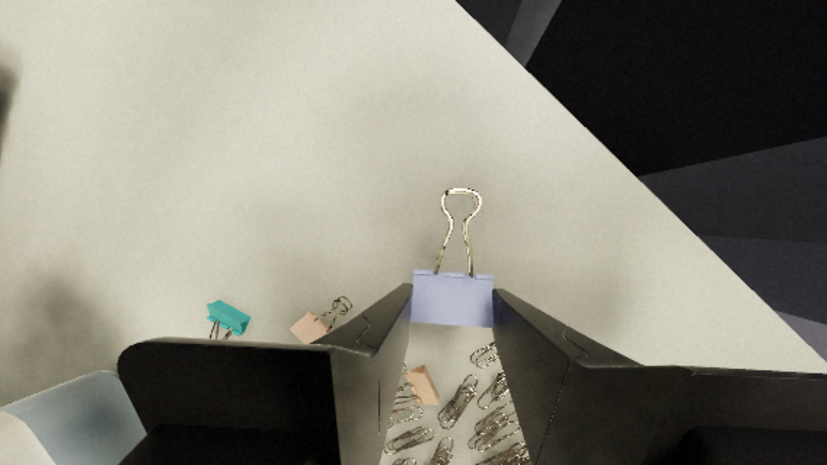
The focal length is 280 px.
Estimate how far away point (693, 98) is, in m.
0.768
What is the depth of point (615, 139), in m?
0.796
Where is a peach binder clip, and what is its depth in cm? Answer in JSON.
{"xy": [420, 381], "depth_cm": 14.7}
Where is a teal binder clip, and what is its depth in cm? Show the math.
Location: (227, 319)
Edges: (206, 319), (250, 319)
Span in the image = 250 - 206 = 44 px
True span ~ 2.4 cm
Depth = focal length * true span / span in the image = 280 * 2.4 / 44 = 15.3 cm
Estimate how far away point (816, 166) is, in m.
0.274
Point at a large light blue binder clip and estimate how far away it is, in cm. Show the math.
Location: (441, 298)
Edges: (452, 188), (452, 325)
Span in the image = 325 - 188 = 137 px
True span ~ 5.2 cm
Depth = focal length * true span / span in the image = 280 * 5.2 / 137 = 10.6 cm
